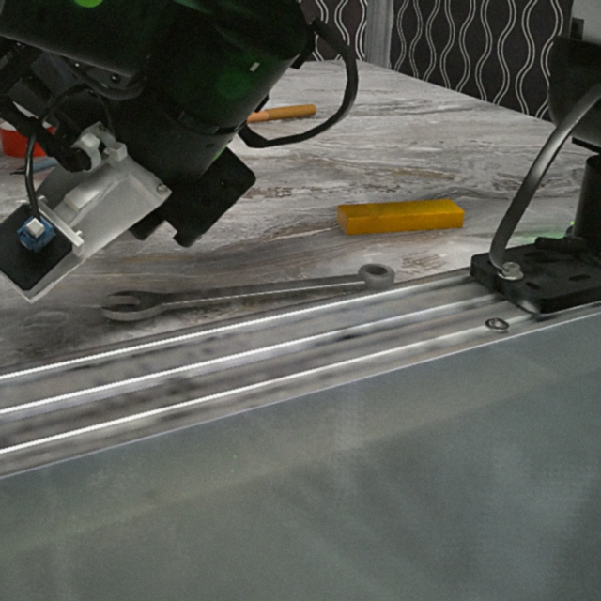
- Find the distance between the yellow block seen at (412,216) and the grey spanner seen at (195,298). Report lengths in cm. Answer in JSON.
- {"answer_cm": 19.0}
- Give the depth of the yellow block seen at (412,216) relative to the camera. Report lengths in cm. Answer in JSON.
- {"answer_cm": 56.9}
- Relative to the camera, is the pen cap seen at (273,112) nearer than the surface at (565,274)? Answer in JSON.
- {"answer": false}
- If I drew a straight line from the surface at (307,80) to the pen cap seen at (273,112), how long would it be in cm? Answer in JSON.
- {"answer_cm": 23.4}
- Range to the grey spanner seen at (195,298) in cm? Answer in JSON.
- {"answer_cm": 45.7}
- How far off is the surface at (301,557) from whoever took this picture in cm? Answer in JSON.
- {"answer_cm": 28.1}
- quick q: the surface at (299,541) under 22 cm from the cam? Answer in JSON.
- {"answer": false}
